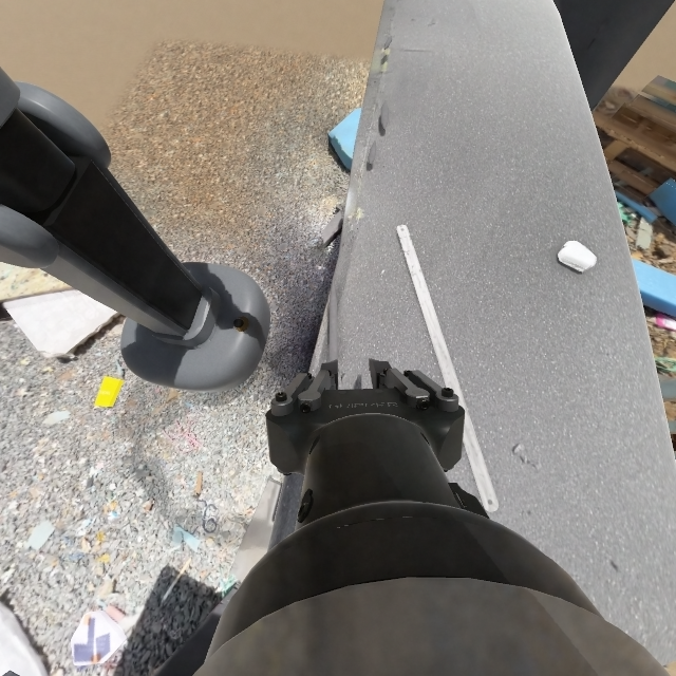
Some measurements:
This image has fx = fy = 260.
How far are the pincers' tips from the spot at <334, 336>? Roughly is fine. -> 0.04 meters
How far in front of the tool tip does the spot at <335, 356> sit along the approach axis, ignoring sideways offset? Roughly is fine. -> 0.02 meters
After a 0.06 meters push forward along its pointing axis, is the end effector still shy of the spot at <333, 318>? Answer yes or no. -> no
I need to point straight at the spot at <333, 318>. How much left/right, how much up/down? Roughly is fine. -> left by 0.02 meters / up by 0.03 meters
Do I correct left or right to get aligned with the spot at <335, 356>? -> left
